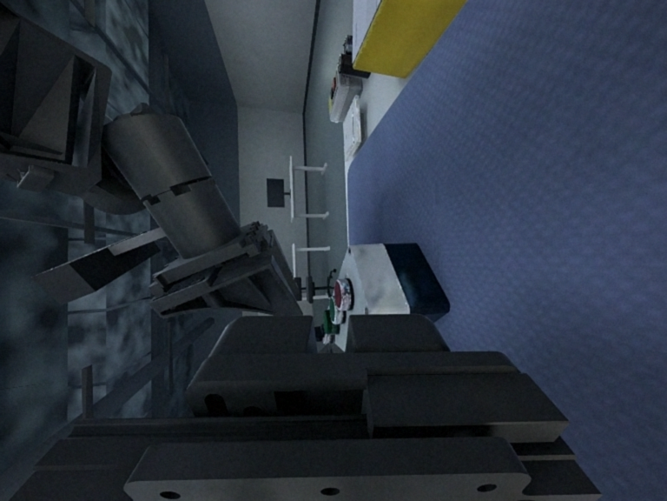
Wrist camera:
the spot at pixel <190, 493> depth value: 1.0 inches
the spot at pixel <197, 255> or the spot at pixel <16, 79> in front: the spot at pixel <16, 79>
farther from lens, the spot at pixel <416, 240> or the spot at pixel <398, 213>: the spot at pixel <398, 213>
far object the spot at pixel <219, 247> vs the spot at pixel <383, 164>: the spot at pixel <383, 164>
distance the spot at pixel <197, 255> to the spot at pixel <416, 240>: 7.8 inches
